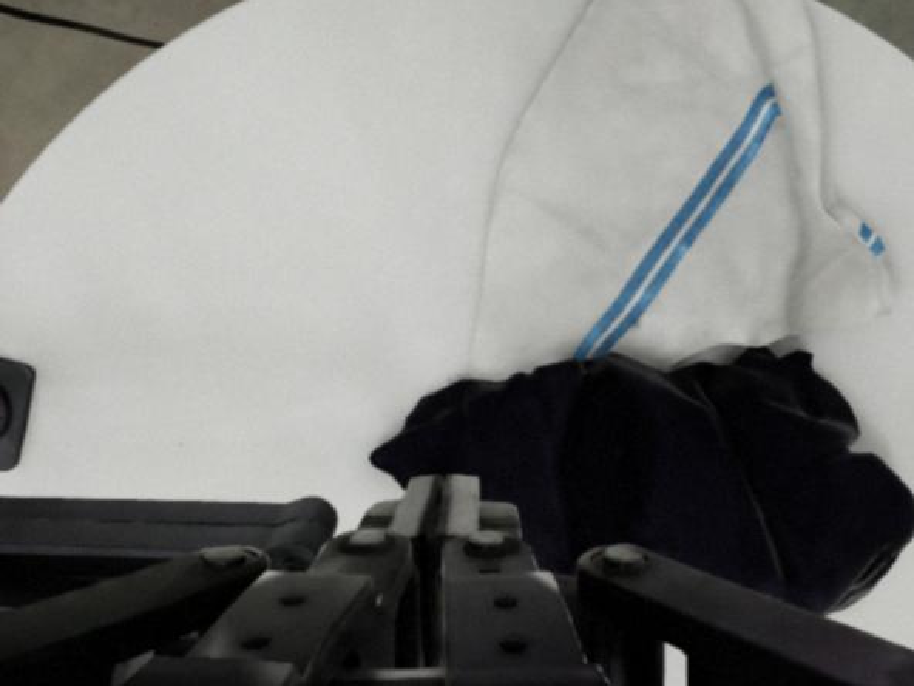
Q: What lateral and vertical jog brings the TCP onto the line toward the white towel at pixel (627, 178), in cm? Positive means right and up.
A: +9.6, +11.0
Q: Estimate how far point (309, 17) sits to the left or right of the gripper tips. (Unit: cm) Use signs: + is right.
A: -10.9
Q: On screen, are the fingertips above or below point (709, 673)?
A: Above.
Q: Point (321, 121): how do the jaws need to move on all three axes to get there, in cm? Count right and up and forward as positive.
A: -10.3, +14.8, +36.6
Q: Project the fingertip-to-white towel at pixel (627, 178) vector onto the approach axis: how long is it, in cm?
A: 35.8
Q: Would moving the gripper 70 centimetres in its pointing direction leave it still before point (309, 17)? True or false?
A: False.
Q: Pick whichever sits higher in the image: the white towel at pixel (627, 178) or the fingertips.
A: The white towel at pixel (627, 178).
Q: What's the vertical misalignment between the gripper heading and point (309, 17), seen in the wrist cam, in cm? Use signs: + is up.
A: +21.2
